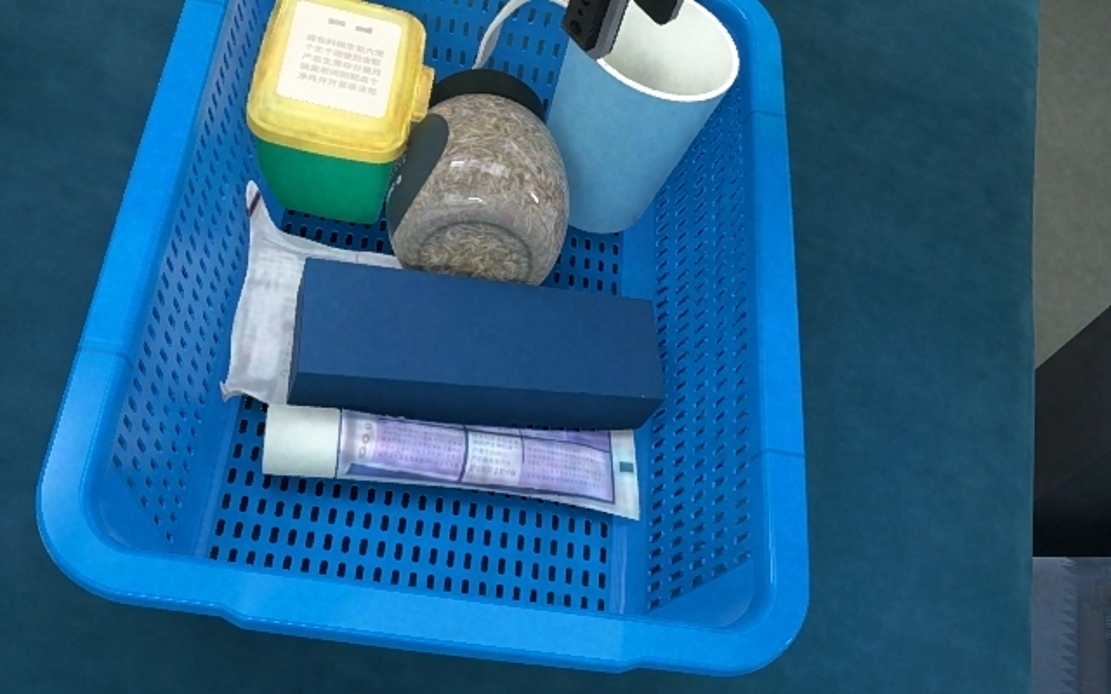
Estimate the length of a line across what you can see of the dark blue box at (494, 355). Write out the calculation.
True size ≈ 16.4 cm
Edge pixels: (293, 330), (662, 376)
Size in pixels = √((662 - 293)² + (376 - 330)²) = 372 px
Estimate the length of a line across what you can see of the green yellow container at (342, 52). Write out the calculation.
True size ≈ 7.3 cm
Edge pixels: (250, 86), (411, 126)
Size in pixels = √((411 - 250)² + (126 - 86)²) = 166 px
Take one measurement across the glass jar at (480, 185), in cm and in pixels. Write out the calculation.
True size ≈ 8.1 cm
Edge pixels: (390, 174), (569, 196)
Size in pixels = √((569 - 390)² + (196 - 174)²) = 180 px
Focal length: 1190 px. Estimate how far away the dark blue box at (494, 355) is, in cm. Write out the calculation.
Distance from the camera = focal length × true size / size in pixels = 1190 × 16.4 / 372 = 52.5 cm
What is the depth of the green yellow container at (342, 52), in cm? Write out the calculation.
Distance from the camera = focal length × true size / size in pixels = 1190 × 7.3 / 166 = 52.3 cm
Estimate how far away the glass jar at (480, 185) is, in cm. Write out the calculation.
Distance from the camera = focal length × true size / size in pixels = 1190 × 8.1 / 180 = 53.5 cm
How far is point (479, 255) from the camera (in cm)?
53.0
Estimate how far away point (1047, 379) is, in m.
0.940
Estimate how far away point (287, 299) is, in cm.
53.0
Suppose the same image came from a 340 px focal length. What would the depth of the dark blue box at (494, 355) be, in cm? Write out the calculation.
Distance from the camera = focal length × true size / size in pixels = 340 × 16.4 / 372 = 15.0 cm
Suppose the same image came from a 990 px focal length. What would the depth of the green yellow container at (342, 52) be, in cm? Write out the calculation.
Distance from the camera = focal length × true size / size in pixels = 990 × 7.3 / 166 = 43.5 cm
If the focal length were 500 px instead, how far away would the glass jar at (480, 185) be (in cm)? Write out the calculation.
Distance from the camera = focal length × true size / size in pixels = 500 × 8.1 / 180 = 22.5 cm
